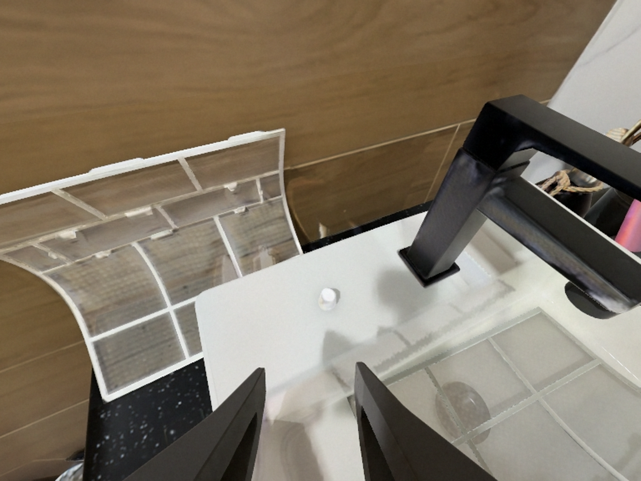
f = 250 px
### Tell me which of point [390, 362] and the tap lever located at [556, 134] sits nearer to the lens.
tap lever located at [556, 134]

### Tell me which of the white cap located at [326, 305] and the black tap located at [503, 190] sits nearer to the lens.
black tap

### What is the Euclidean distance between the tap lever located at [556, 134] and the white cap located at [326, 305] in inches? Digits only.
6.7

